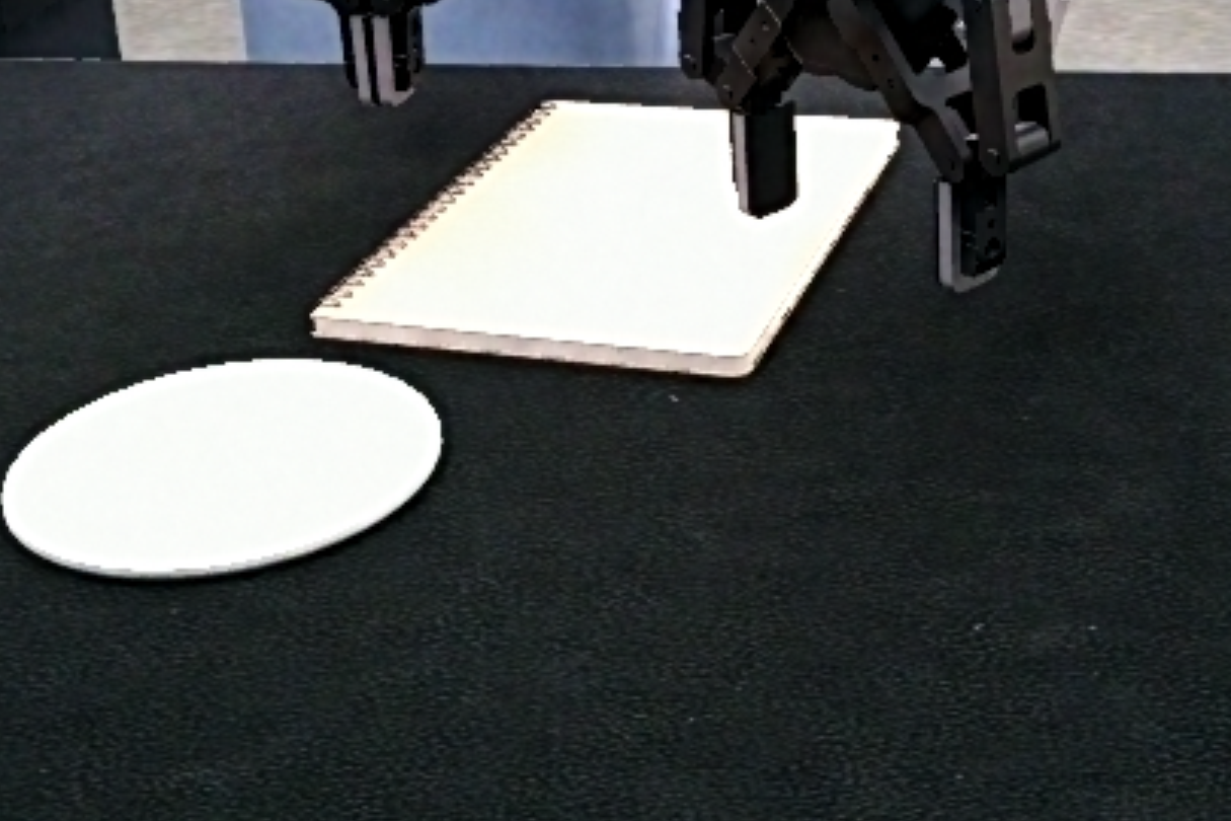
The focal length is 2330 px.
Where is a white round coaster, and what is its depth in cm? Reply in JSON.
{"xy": [159, 469], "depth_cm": 68.7}
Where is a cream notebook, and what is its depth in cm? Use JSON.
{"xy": [545, 220], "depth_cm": 85.3}
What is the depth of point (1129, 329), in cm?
77.6
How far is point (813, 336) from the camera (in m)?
0.78
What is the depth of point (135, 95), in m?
1.01
